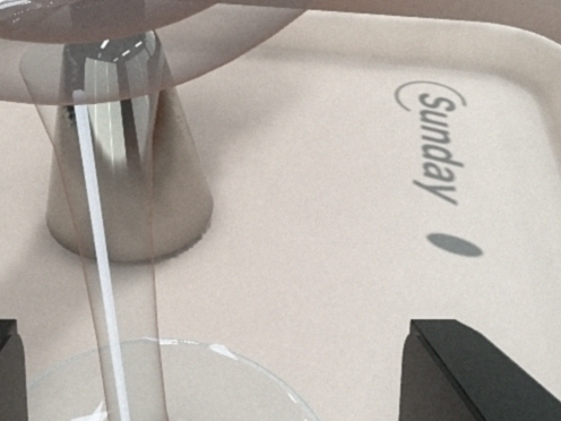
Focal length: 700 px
Question: Which is nearer in depth, pixel (309, 41) or pixel (429, 403)?
A) pixel (309, 41)
B) pixel (429, 403)
Answer: B)

Question: Guess how far pixel (337, 289) is from the lens.
A) 17cm
B) 34cm
C) 24cm
Answer: A)

Question: Tell me the distance from the viewpoint to pixel (365, 117).
A) 12cm
B) 23cm
Answer: B)

Question: Give me the range from the camera to pixel (205, 125).
A) 44cm
B) 22cm
Answer: B)

Question: Can you tell how far pixel (346, 80) is from the camera?
A) 8cm
B) 44cm
C) 25cm
D) 14cm
Answer: C)

